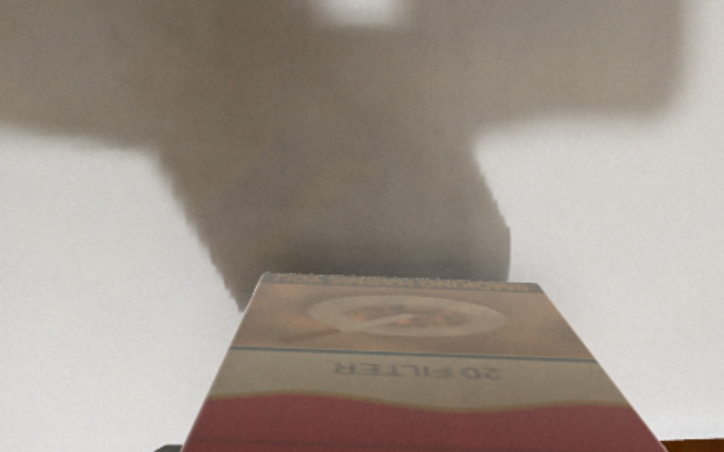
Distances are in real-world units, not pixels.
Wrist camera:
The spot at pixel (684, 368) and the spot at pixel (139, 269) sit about 122 mm from each other.
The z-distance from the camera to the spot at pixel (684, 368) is 187 mm.
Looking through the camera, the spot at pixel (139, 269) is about 180 mm away.
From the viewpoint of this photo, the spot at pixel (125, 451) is 185 mm away.
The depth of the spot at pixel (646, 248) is 183 mm.
